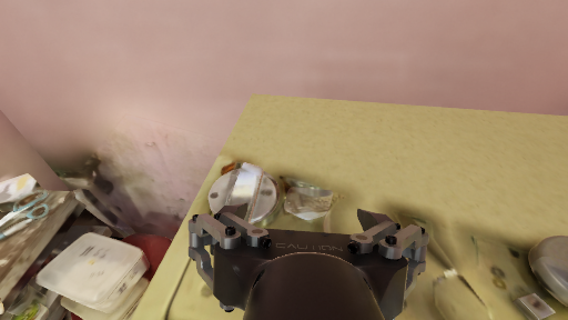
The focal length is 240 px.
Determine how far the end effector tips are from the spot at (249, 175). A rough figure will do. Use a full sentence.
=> From the fingertips, the distance to the spot at (249, 175) comes to 8 centimeters.
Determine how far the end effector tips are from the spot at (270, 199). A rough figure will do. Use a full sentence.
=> From the fingertips, the distance to the spot at (270, 199) comes to 6 centimeters.
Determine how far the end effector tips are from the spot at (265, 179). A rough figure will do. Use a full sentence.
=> From the fingertips, the distance to the spot at (265, 179) comes to 8 centimeters.
